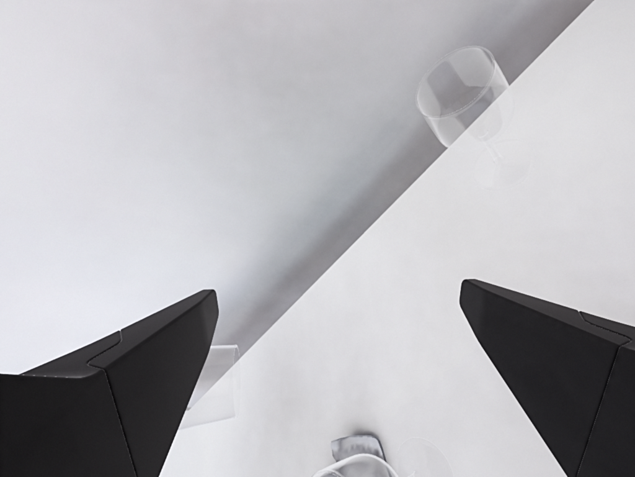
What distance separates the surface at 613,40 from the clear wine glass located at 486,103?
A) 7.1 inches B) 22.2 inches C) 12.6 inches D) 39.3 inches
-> A
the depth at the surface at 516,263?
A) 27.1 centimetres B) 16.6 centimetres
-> A
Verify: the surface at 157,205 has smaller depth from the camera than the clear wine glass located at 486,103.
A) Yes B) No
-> B
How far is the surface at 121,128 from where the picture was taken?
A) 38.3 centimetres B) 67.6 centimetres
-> A
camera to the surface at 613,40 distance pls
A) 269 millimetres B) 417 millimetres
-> A
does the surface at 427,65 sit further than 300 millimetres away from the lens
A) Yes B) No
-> A
